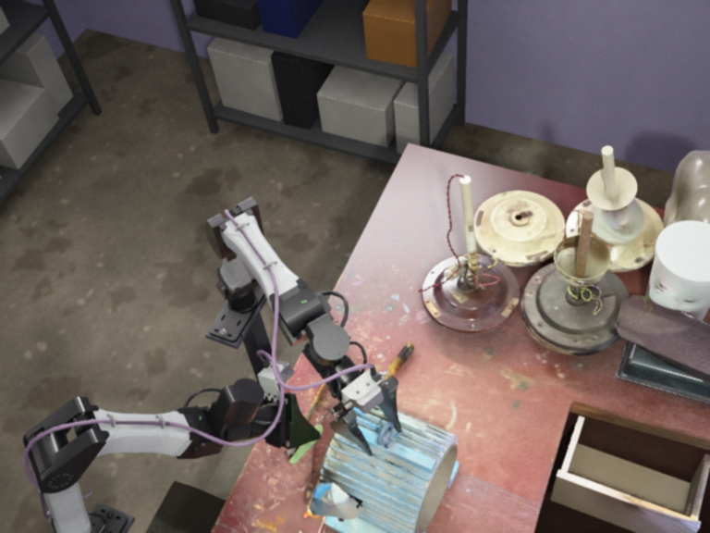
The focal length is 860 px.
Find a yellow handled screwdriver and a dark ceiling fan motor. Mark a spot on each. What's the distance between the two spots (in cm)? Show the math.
Yellow handled screwdriver: pixel (392, 369), depth ≈ 177.2 cm
Dark ceiling fan motor: pixel (579, 291), depth ≈ 171.1 cm
Difference across the image ≈ 40.6 cm
Depth difference = 177.2 − 171.1 = 6.1 cm
Total distance = √(difference across the image² + depth difference²) = √(40.6² + 6.1²) = 41.1 cm
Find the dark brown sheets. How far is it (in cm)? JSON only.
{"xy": [692, 342], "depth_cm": 166.0}
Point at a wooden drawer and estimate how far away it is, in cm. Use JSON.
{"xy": [654, 497], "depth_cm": 180.5}
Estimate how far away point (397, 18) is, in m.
2.905
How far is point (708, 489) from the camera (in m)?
1.831
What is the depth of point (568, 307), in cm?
174.3
